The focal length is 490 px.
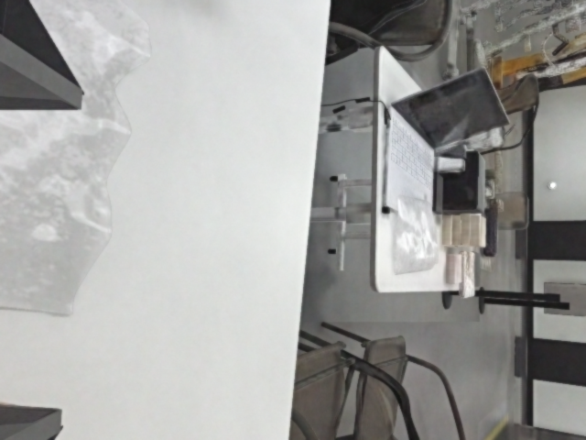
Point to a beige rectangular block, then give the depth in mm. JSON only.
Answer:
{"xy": [456, 240], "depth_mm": 1610}

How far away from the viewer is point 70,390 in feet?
1.142

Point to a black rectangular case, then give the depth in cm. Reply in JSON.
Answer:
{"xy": [436, 186], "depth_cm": 151.5}

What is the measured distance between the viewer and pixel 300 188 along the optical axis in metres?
0.634

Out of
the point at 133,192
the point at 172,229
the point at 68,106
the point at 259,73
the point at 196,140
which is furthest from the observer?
the point at 259,73

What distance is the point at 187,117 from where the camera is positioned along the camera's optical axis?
1.492ft

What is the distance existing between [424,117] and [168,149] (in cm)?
99.2

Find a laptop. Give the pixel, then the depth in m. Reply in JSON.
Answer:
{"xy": [454, 102], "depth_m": 1.229}

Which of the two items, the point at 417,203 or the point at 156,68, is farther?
the point at 417,203

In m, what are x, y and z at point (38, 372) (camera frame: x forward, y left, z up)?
(0.328, 0.170, -0.102)

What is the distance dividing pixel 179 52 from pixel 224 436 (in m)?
0.376

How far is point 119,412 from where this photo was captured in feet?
1.259

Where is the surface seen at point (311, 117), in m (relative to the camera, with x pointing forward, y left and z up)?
(0.663, -0.025, 0.138)

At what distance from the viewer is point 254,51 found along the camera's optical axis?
0.549 m

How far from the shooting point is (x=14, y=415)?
130mm

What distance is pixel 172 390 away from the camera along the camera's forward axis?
0.433 m

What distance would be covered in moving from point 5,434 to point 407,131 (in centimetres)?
127.3

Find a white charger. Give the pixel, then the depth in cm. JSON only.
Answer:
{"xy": [458, 163], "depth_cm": 148.9}

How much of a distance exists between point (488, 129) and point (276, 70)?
102.8 cm

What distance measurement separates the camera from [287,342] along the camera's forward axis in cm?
59.9

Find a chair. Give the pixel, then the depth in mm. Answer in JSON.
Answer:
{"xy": [313, 399], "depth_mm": 1431}

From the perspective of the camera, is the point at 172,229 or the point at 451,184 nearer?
the point at 172,229
